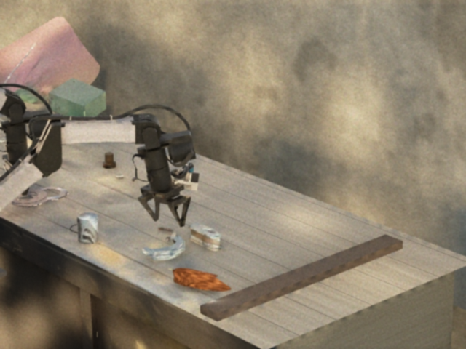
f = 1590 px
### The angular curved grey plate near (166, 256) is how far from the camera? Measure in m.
4.00 meters.

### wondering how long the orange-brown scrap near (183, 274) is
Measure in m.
0.13 meters.

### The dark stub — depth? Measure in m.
4.63 meters.

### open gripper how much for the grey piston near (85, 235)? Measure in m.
0.05 meters.

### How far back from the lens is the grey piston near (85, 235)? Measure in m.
4.10 meters.

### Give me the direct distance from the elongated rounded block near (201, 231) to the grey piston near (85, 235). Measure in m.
0.30 meters.

